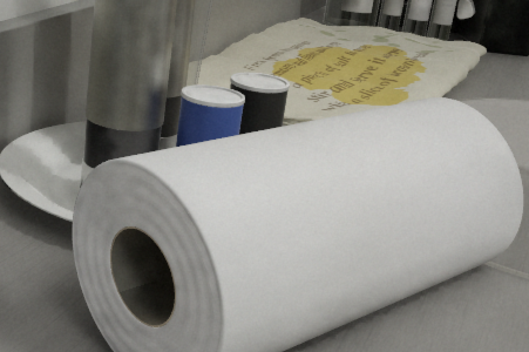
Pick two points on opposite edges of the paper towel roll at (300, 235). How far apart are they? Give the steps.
Actual size ≈ 11.1 cm
Edges: (279, 126), (320, 334)
Apparent size = √((320 - 279)² + (334 - 126)²) = 212 px
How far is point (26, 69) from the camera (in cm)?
72.5
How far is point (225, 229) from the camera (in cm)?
44.7
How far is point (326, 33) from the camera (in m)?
1.234
